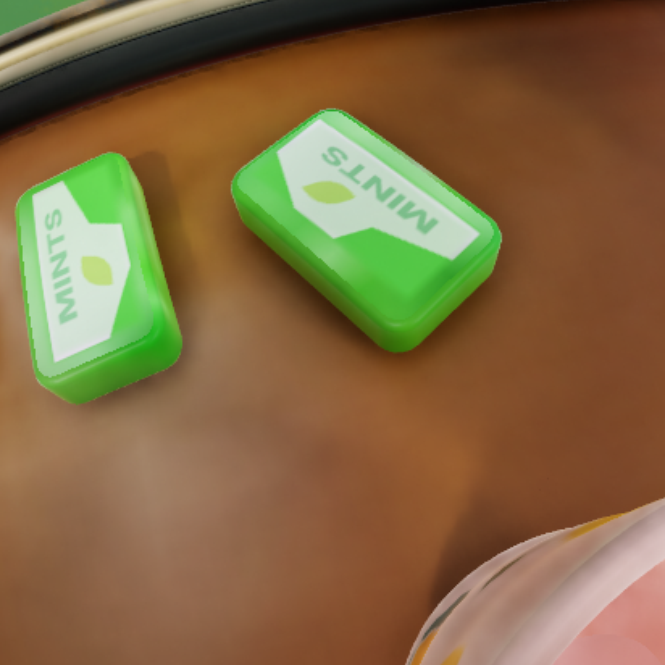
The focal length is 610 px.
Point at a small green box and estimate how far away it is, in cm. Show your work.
Position in the image: (320, 205)
Endpoints: (310, 282), (418, 163)
Apparent span = sqrt((418 - 310)^2 + (282 - 163)^2) = 161 px
True span ≈ 5.4 cm
Depth = focal length * true span / apparent span = 610 * 5.4 / 161 = 20.5 cm
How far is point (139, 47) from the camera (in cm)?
22.4
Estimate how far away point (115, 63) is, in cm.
22.4
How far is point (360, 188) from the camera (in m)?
0.192
